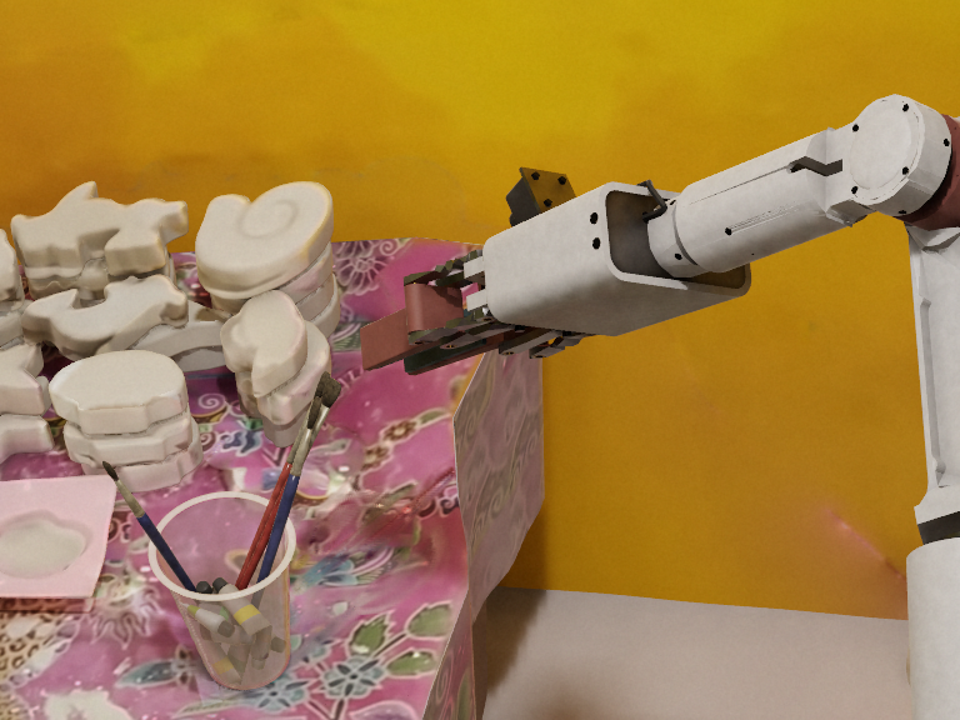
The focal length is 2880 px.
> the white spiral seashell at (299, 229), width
About 0.08 m.
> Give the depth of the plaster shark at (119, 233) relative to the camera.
About 1.61 m.
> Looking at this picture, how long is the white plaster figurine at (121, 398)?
About 0.07 m.
